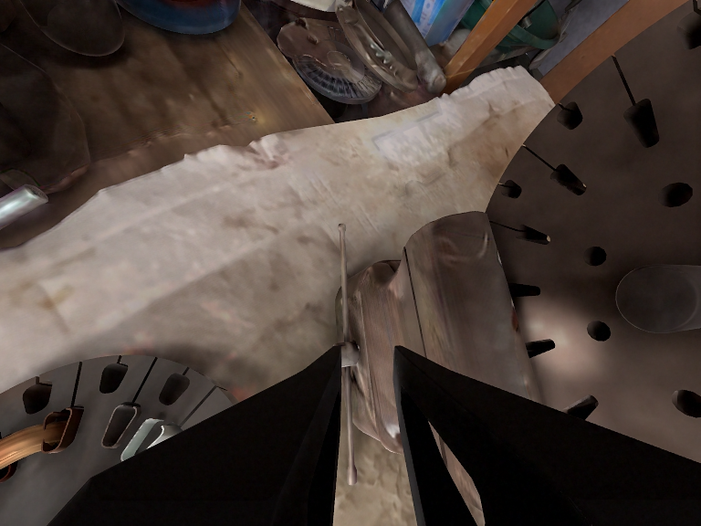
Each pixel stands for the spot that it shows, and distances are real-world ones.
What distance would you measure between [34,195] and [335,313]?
214mm

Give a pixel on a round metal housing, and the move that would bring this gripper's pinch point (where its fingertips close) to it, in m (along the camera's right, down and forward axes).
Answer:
[388, 65], offset (0.048, -0.320, 0.297)

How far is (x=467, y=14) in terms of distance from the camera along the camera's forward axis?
72.7 cm

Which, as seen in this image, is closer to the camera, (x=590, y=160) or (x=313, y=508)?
(x=313, y=508)

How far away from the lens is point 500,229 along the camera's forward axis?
119 millimetres

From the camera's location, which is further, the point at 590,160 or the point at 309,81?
the point at 309,81

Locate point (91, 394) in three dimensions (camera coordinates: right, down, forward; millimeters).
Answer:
(-115, 59, 122)

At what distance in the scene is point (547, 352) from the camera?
3.95 inches

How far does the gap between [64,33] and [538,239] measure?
417 millimetres

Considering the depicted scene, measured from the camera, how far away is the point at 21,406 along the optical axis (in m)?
0.12

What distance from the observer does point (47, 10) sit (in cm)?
23.4

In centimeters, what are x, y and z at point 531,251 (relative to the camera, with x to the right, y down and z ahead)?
(7.0, -0.4, 10.6)

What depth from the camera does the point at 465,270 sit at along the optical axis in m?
0.11

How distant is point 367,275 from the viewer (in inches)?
6.95

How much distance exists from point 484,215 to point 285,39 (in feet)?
1.48

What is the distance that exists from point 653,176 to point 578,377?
0.06 meters

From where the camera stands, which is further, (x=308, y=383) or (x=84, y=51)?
(x=84, y=51)

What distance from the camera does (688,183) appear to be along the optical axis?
69mm
